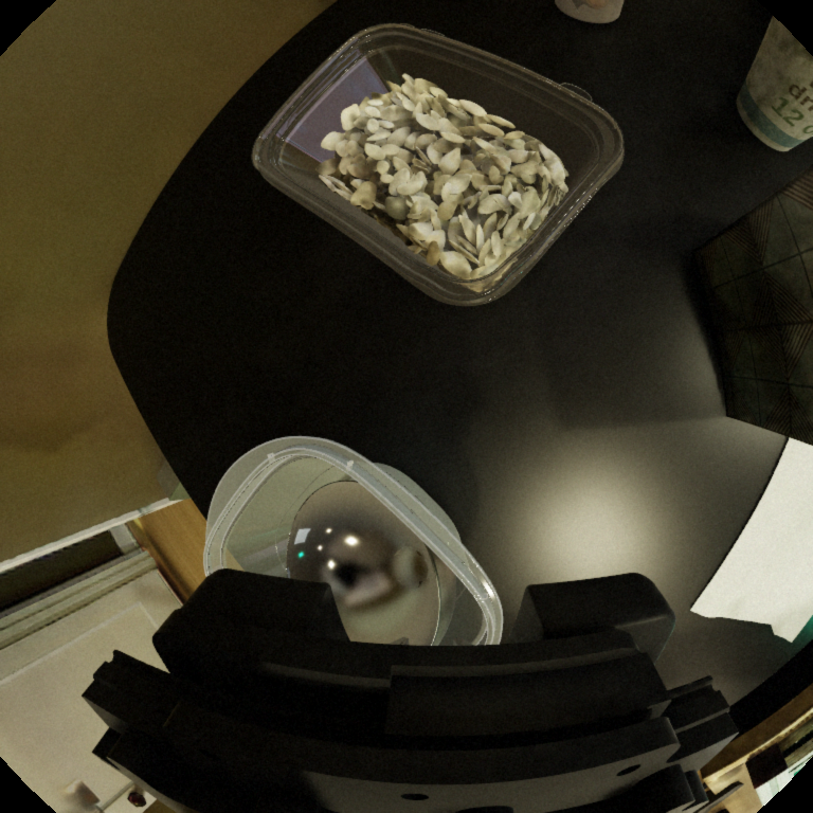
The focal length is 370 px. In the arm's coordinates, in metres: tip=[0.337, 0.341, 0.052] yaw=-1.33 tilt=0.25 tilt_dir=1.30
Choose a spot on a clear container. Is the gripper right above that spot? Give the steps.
Clear container: at (498, 82)
Where the gripper would land: (445, 606)
Offset right in the image: about 0.029 m
Offset up in the image: about 0.278 m
Image right, in the arm's axes = (cos(yaw), sin(yaw)) = (cos(-1.33), sin(-1.33)) = (0.238, -0.971)
Image up, in the arm's axes = (-sin(yaw), cos(yaw)) = (0.971, 0.238)
Move = offset right * image right + offset up * image up = 0.029 * (0.238, -0.971) + 0.278 * (0.971, 0.238) = (0.277, 0.038) m
Target = tip + move = (0.337, 0.341) + (0.277, 0.038) = (0.614, 0.379) m
Distance to move = sqrt(0.277^2 + 0.038^2) = 0.280 m
Lined up (within 0.02 m)? 0.280 >= 0.02, so no
